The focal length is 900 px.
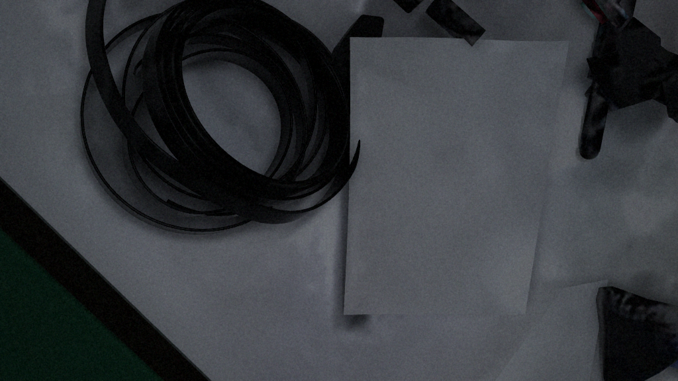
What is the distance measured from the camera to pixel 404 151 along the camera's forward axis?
0.84 metres

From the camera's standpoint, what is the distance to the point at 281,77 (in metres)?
0.83

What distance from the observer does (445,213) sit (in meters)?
0.86

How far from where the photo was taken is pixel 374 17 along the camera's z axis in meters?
0.85

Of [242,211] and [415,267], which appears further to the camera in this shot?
[415,267]

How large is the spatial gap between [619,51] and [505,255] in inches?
8.93

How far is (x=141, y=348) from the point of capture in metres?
1.46

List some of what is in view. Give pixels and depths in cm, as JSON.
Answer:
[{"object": "black coiled strap", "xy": [172, 100], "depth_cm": 71.9}, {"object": "white paper sheet", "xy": [482, 102], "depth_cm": 86.5}]

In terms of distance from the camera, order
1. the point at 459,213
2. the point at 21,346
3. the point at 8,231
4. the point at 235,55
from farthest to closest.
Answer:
1. the point at 8,231
2. the point at 459,213
3. the point at 235,55
4. the point at 21,346

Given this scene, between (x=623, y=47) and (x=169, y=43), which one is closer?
(x=169, y=43)

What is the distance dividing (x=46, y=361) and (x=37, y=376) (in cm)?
1.4

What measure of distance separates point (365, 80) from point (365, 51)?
26mm

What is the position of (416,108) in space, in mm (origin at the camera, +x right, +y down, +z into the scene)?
(73, -77, 846)

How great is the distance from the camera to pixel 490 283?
87.2 centimetres

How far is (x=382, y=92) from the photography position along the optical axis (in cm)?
83.1

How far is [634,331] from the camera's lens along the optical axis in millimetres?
894

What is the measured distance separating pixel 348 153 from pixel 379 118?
0.04 metres

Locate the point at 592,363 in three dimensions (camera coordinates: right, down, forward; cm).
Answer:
(25.2, 17.2, 89.1)
